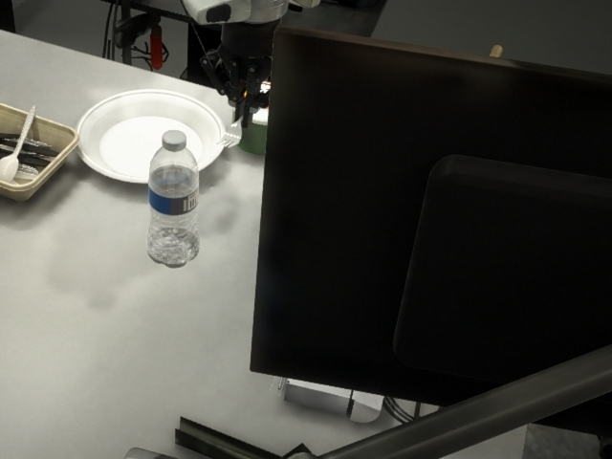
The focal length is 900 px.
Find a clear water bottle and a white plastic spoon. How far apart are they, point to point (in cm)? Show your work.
Clear water bottle: pixel (169, 212), depth ≈ 111.5 cm
White plastic spoon: pixel (9, 169), depth ≈ 125.3 cm
Offset in the image plane ≈ 25.3 cm
Depth offset = 125.3 - 111.5 = 13.8 cm
Straight-line distance = √(offset in the image plane² + depth offset²) = √(25.3² + 13.8²) = 28.8 cm
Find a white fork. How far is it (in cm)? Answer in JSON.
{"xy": [235, 134], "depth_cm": 122.8}
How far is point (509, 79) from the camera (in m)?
0.642
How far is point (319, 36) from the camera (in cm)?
64.4
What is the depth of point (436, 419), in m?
0.689
